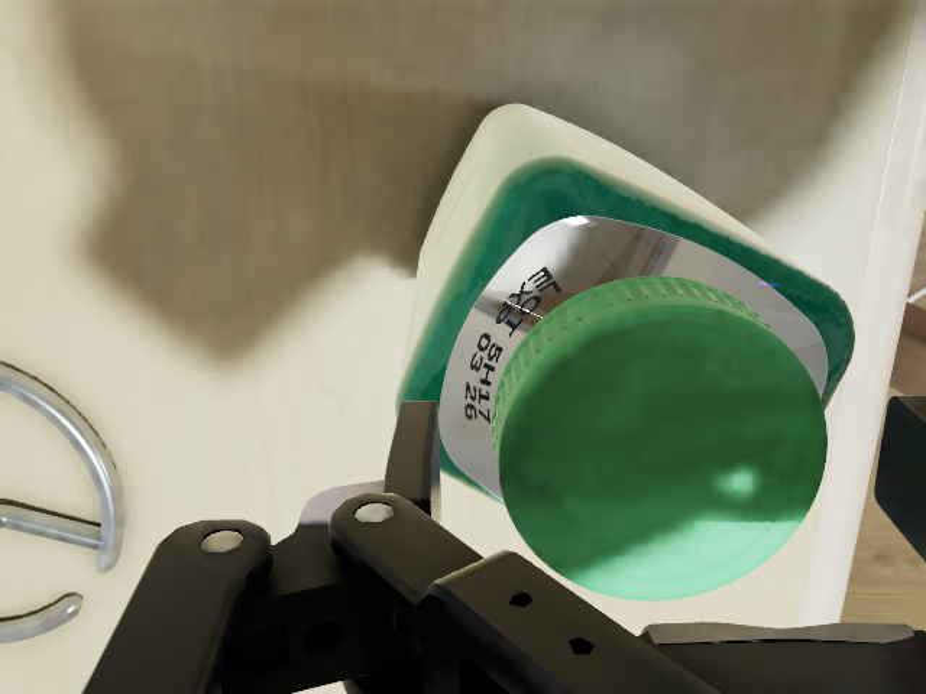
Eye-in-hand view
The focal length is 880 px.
Give the straight-line distance between the silver paper towel holder located at <48, 399> and the tool tip.
Roughly 0.270 m.
Give the straight-line distance between the spot at pixel <502, 544> and the tool tip.
Roughly 0.225 m.
Give the straight-line distance between the spot at pixel <896, 295> and the tool tip.
Roughly 0.227 m.
Give the straight-line distance between the spot at pixel <342, 249> and the tool tip.
Roughly 0.195 m.
